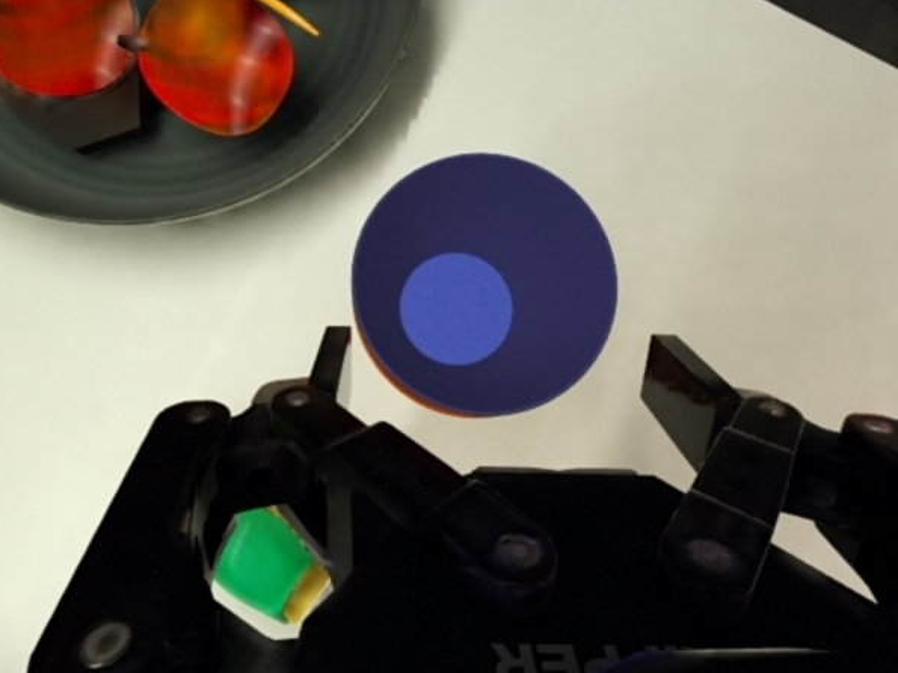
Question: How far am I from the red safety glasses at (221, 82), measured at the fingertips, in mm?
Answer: 158 mm.

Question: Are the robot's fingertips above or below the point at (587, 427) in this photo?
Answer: Above.

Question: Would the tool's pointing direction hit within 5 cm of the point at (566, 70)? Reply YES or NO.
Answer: NO.

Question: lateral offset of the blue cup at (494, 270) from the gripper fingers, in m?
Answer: 0.011 m to the right.

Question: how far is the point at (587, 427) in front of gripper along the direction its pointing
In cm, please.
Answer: 5.6 cm.

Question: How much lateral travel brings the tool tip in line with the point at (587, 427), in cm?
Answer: 5.4 cm to the right.

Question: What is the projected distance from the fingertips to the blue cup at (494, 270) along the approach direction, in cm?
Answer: 7.1 cm.

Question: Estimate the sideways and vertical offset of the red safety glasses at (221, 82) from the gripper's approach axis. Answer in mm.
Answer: 104 mm to the left, then 76 mm up.

